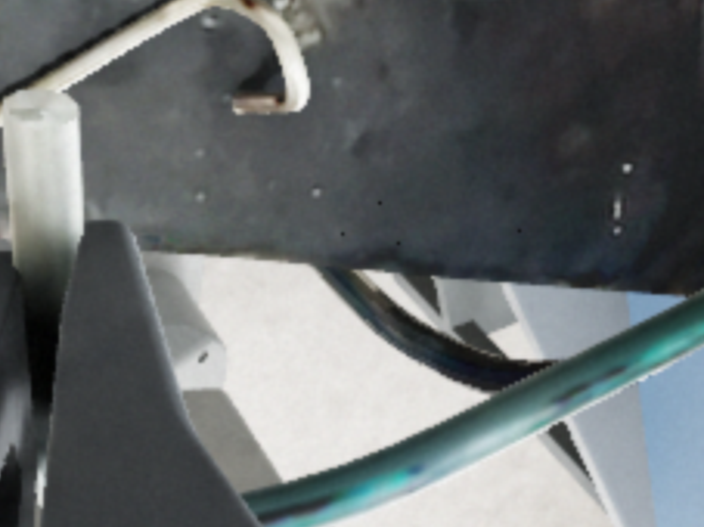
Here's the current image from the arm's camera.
Measured from the camera, the large hex key at (336, 497) is 15 cm away.
The 3D distance between the hooked metal rod at (165, 10) and the point at (572, 503) comes to 179 cm.
When the point at (572, 503) and the hooked metal rod at (165, 10) are compared by distance to the camera, the closer is the hooked metal rod at (165, 10).
